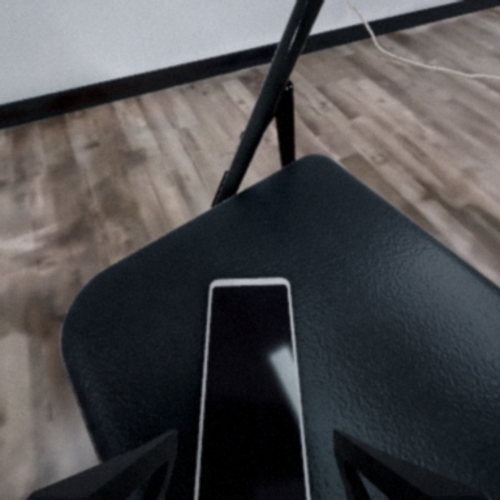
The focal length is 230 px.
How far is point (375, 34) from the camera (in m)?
1.35
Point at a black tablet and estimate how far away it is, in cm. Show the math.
Pixel: (261, 376)
Edge pixels: (202, 388), (299, 388)
Apparent span = 299 - 202 = 97 px
Physical span ≈ 7.8 cm
Depth = focal length × physical span / apparent span = 230 × 7.8 / 97 = 18.5 cm
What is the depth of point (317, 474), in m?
0.17
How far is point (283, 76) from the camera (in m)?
0.22
